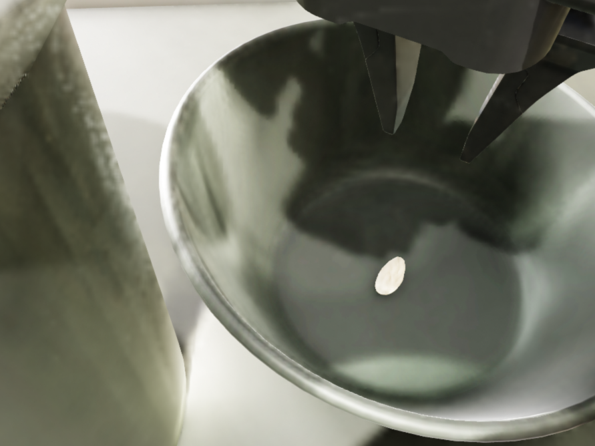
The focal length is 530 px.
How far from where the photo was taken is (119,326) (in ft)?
0.47

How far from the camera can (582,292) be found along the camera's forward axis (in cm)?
24.0

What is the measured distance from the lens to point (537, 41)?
3.05 inches

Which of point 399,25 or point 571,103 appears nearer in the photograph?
point 399,25

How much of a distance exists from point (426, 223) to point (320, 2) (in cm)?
22.3

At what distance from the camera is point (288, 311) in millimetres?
261

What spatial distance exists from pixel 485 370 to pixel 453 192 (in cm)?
11.0

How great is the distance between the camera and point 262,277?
26.7 cm

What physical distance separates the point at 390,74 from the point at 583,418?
0.12 meters

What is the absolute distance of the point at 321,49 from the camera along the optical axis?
27.3cm

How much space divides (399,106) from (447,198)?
0.14m

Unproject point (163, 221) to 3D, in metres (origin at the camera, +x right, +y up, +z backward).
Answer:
(-0.073, 0.001, -0.297)

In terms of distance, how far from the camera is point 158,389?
18.5 centimetres

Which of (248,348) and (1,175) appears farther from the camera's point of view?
(248,348)

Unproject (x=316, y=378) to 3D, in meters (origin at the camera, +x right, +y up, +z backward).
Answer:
(0.006, -0.046, -0.156)

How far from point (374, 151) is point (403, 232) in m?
0.05

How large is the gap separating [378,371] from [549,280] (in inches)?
3.99

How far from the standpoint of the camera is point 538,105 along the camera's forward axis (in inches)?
10.63

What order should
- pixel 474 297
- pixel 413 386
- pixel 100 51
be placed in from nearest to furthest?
1. pixel 413 386
2. pixel 474 297
3. pixel 100 51

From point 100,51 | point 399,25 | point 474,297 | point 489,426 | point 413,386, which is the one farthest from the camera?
point 100,51

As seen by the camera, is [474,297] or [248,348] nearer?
[248,348]

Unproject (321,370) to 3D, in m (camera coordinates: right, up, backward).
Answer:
(0.011, -0.067, -0.239)

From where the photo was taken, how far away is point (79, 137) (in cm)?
11.0
